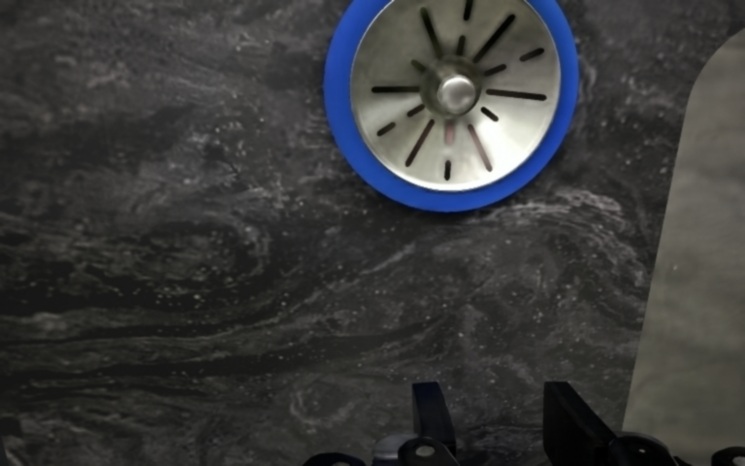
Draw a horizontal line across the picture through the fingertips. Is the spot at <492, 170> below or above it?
above
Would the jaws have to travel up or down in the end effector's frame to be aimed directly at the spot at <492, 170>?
up
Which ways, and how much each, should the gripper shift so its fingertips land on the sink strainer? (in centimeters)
0.4cm left / 10.5cm up / 6.7cm forward
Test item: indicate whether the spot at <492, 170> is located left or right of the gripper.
right
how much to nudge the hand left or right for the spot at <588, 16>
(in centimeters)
5.9cm right
